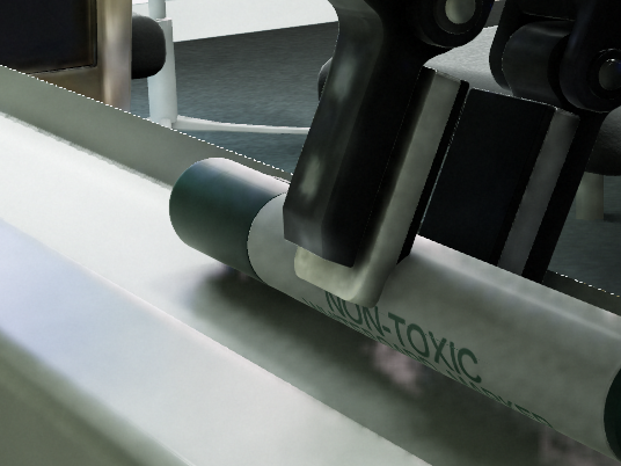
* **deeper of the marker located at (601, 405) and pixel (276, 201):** pixel (276, 201)
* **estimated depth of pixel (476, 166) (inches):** 12.0
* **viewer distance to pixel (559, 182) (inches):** 11.8
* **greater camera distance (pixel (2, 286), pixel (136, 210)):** pixel (136, 210)
